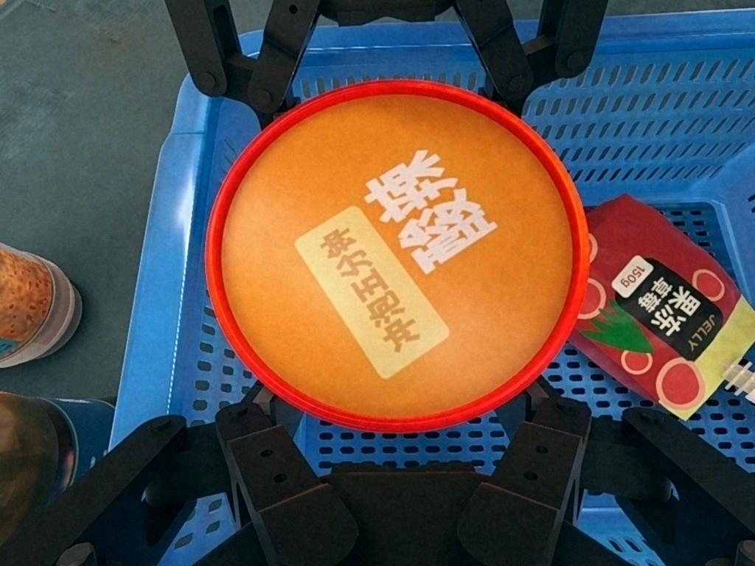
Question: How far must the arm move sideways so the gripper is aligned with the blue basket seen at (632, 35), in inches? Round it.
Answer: 4 in to the right

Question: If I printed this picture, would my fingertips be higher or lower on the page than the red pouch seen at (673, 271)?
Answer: lower

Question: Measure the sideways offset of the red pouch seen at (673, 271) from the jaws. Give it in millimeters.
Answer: 150 mm to the right

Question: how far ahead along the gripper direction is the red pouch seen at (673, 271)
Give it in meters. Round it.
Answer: 0.07 m

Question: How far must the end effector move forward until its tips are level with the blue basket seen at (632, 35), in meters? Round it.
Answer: 0.06 m

